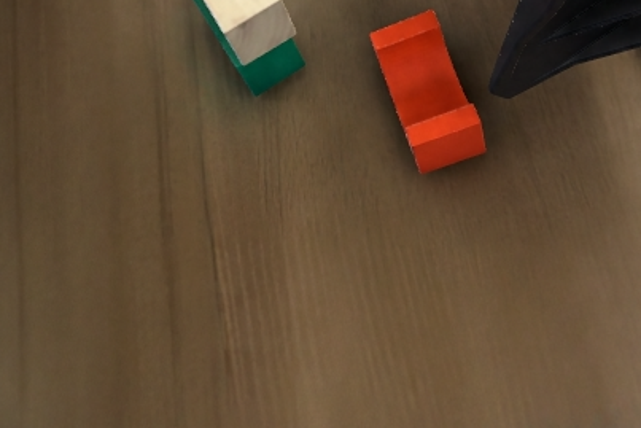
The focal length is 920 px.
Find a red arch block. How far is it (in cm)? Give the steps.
Location: (430, 131)
Opposite edges: (402, 21), (455, 162)
Apparent span = sqrt((455 - 402)^2 + (162 - 21)^2) = 151 px
True span ≈ 6.5 cm
Depth = focal length * true span / apparent span = 920 * 6.5 / 151 = 39.6 cm
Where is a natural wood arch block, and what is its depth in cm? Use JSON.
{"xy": [264, 24], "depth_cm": 40.3}
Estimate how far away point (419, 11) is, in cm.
43.7
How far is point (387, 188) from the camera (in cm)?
40.4
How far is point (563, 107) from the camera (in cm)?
39.2
